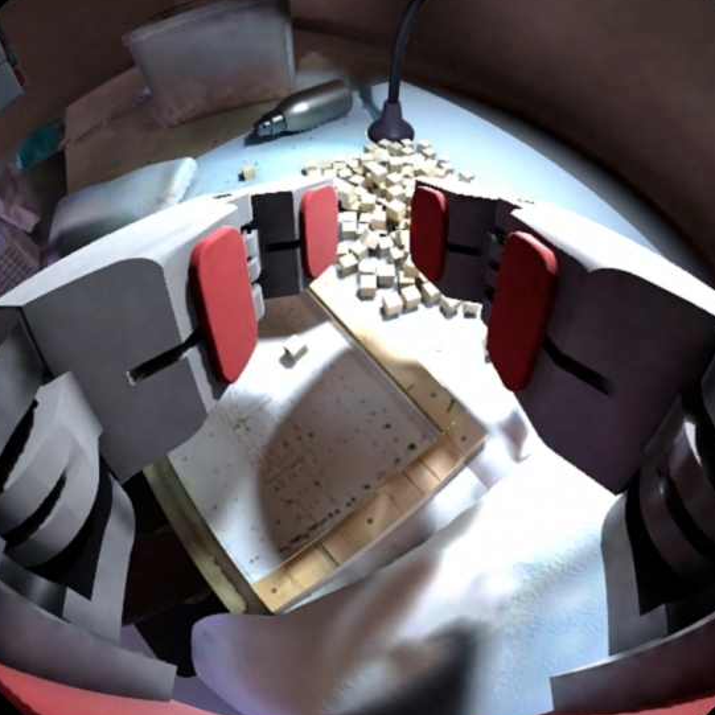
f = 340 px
Of point (253, 473) and point (413, 123), the one sitting further away is point (413, 123).
The straight-line distance between point (666, 130) and point (413, 123) is 42.5 centimeters.
Comparing the tub at (230, 66) with point (354, 653), the nearer to the camera is point (354, 653).
Of point (267, 234) and point (455, 329), the one nearer the lens is point (267, 234).
